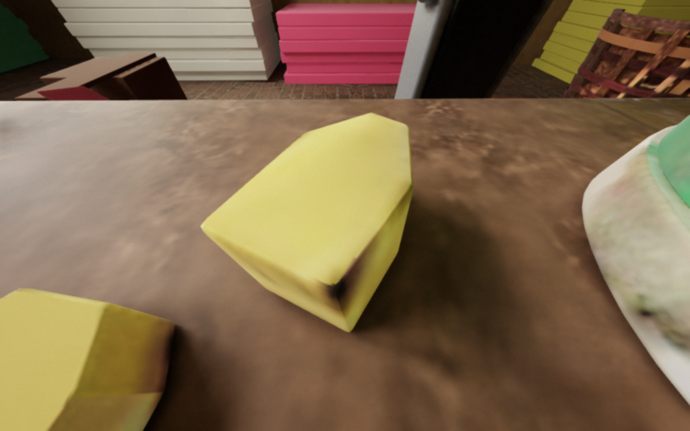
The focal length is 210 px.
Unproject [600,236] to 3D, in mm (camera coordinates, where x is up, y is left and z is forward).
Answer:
(-10, -127, 104)

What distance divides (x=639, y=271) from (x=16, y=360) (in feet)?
0.675

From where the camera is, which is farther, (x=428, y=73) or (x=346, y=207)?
(x=428, y=73)

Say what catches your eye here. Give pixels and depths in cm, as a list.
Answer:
- yellow foam scrap (308, 239): 5.3 cm

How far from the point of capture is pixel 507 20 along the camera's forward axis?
0.370 m

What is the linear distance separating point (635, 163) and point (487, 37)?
0.437 meters

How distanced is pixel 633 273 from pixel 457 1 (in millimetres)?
468

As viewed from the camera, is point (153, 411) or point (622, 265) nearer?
point (153, 411)

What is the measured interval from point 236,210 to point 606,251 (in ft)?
0.524

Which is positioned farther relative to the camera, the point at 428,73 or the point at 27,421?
the point at 428,73

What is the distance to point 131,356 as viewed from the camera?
2.50 inches

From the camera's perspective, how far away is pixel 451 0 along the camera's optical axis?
1.135ft

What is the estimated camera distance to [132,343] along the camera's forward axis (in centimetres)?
6.5

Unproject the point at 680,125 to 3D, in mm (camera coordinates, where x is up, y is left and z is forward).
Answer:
(44, -165, 102)

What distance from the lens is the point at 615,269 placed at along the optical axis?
0.092 meters

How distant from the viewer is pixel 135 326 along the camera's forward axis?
0.068m

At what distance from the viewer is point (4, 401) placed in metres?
0.049

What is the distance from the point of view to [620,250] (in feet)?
0.301
